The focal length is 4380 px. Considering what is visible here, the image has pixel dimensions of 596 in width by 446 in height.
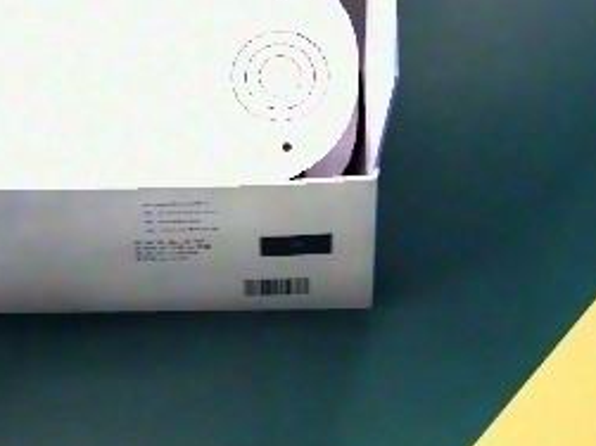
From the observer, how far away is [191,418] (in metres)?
1.37

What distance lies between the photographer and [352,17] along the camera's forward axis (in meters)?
1.38

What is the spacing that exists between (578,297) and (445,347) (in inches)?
1.78

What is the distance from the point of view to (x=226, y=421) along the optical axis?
1372mm

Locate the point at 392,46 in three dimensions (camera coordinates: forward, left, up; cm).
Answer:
(125.8, -2.7, 5.1)

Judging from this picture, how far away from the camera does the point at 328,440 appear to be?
1370mm

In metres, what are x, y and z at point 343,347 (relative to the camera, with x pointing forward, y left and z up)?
(1.382, -0.014, -0.039)

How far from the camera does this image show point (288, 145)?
1.30 metres

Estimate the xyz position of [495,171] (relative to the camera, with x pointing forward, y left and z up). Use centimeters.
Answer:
(140.4, -6.3, 1.6)

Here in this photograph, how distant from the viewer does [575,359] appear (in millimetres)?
964

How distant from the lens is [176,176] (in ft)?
4.27

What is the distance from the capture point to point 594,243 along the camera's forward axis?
1.40m

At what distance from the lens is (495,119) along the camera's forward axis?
141.1cm
